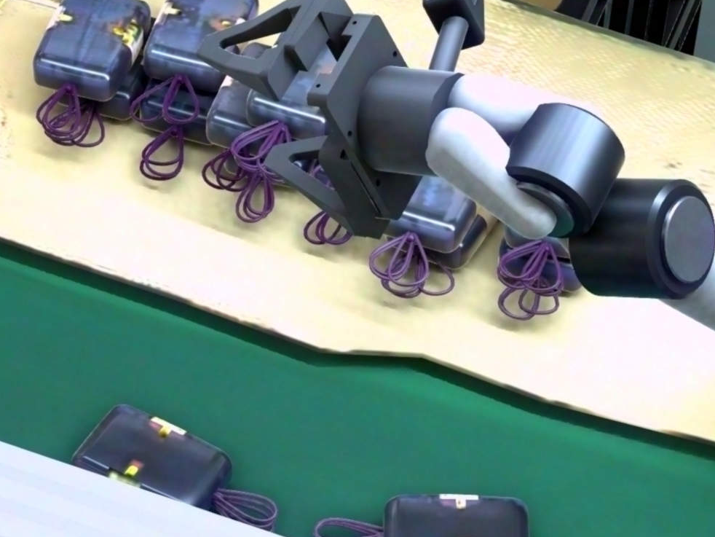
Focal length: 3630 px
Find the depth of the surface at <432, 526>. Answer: Approximately 2.16 meters
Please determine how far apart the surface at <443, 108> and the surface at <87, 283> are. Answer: Approximately 0.46 meters
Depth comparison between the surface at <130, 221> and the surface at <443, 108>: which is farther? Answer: The surface at <130, 221>
